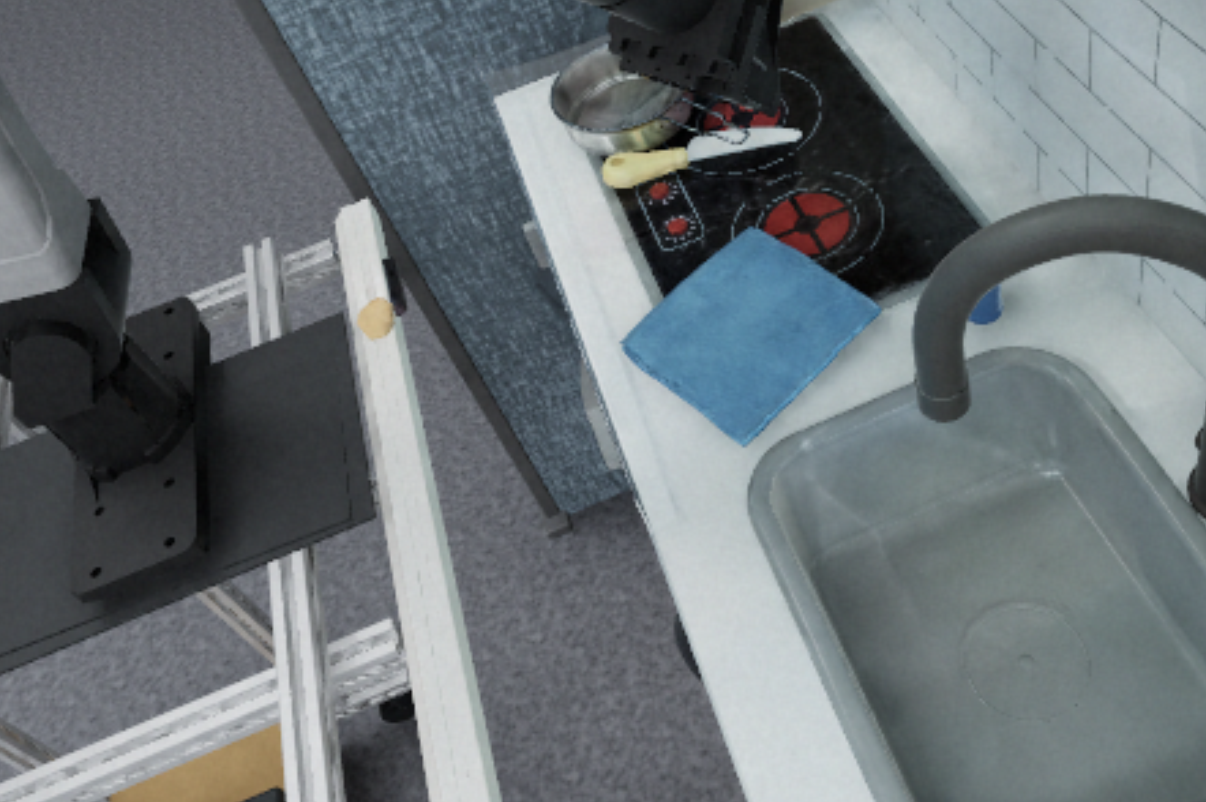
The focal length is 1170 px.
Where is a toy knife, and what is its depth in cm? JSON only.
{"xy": [618, 167], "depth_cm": 74.7}
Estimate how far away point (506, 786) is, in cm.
116.7
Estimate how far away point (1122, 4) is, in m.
0.504
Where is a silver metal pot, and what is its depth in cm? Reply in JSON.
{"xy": [593, 110], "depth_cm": 81.6}
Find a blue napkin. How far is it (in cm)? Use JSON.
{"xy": [738, 383], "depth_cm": 62.1}
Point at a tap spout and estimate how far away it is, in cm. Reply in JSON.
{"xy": [950, 396], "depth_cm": 49.1}
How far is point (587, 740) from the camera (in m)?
1.180
